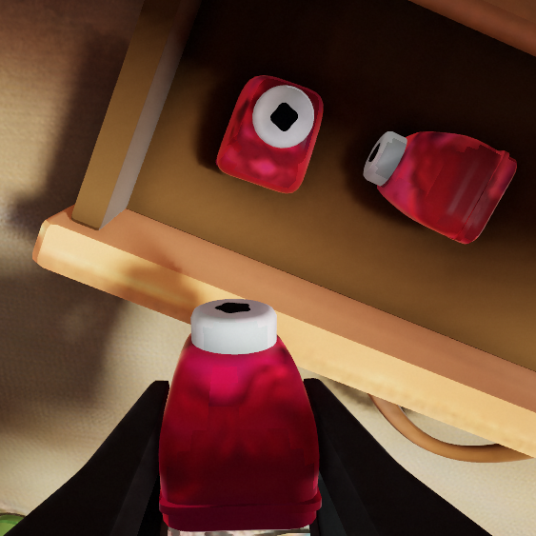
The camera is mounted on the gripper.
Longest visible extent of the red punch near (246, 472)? roughly 3.8 cm
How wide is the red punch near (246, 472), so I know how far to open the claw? roughly 2.4 cm
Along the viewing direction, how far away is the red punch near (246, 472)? roughly 8.5 cm
